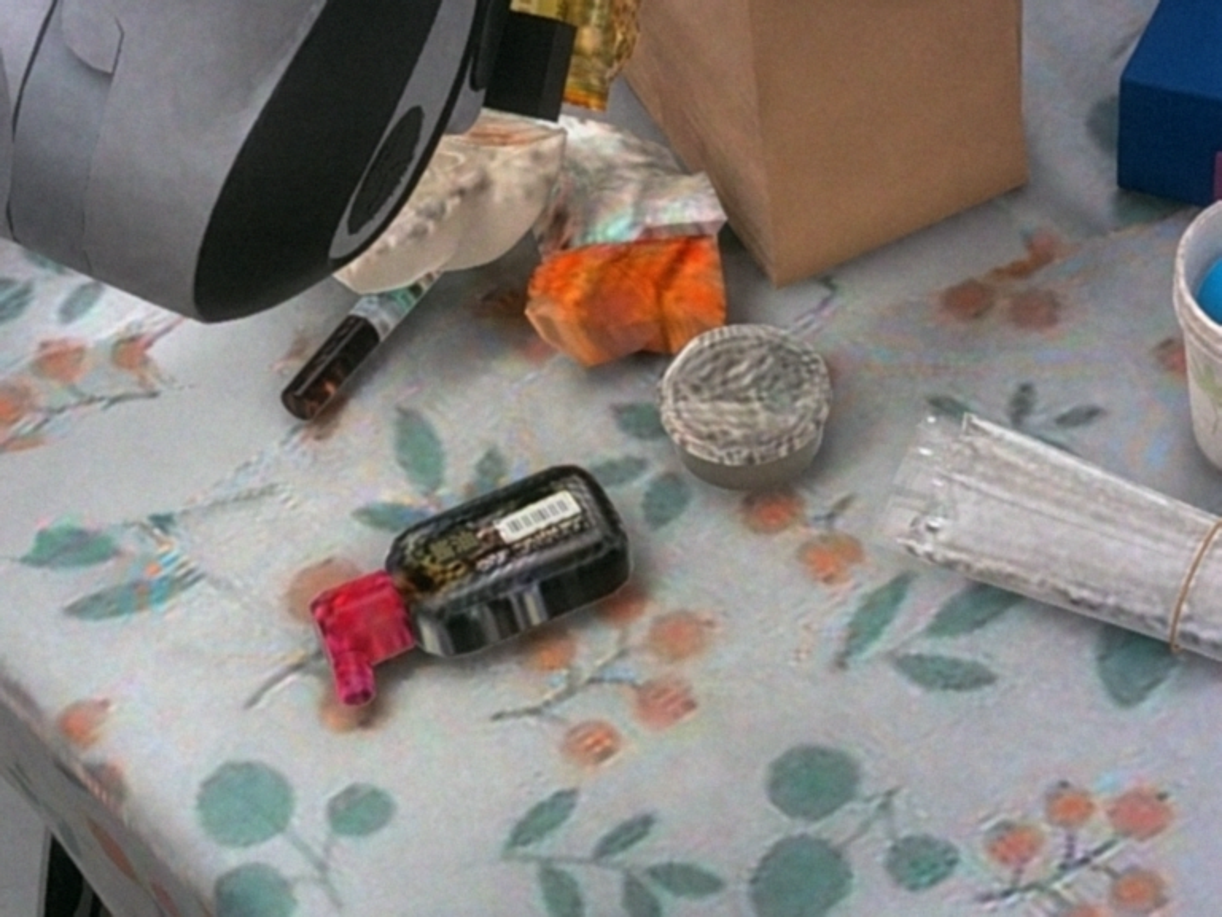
The physical width of the dark bottle located at (556, 546) comes out to 0.048 m.
In real life, the dark bottle located at (556, 546) is about 0.078 m long.
The dark bottle located at (556, 546) appears at a camera distance of 1.170 m.
